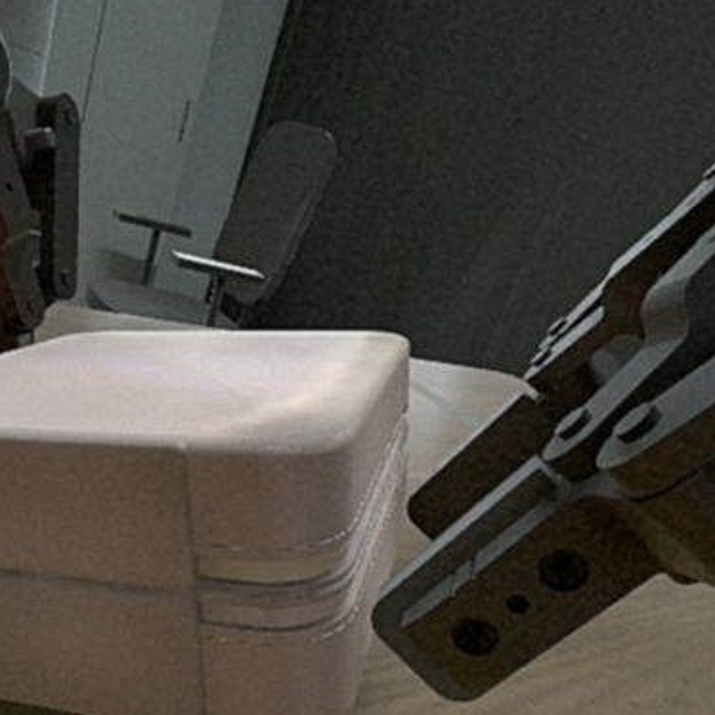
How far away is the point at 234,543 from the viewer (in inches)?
3.73

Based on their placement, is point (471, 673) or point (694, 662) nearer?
point (471, 673)

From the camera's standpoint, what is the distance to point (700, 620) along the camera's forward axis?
31.3cm

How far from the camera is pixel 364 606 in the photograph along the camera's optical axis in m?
0.116

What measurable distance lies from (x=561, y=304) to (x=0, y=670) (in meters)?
2.010

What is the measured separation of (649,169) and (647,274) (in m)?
1.915

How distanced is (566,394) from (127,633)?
10.1 centimetres

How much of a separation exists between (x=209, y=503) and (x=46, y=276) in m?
0.127

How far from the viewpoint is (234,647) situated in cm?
9.8

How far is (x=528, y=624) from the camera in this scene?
0.099 m

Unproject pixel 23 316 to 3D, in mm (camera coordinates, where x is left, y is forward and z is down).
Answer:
(88, 178, -11)

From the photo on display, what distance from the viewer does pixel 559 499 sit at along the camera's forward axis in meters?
0.098

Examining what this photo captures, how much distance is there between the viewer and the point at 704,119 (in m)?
1.817

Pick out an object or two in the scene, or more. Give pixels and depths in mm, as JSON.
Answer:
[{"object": "pale pink box", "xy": [180, 522], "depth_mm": 94}]

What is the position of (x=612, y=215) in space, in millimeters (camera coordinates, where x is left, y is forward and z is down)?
(-628, 1951, -343)

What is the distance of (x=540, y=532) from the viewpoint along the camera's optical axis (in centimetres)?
9.7

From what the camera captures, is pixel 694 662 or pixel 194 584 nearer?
pixel 194 584

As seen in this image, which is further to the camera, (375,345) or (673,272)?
(375,345)
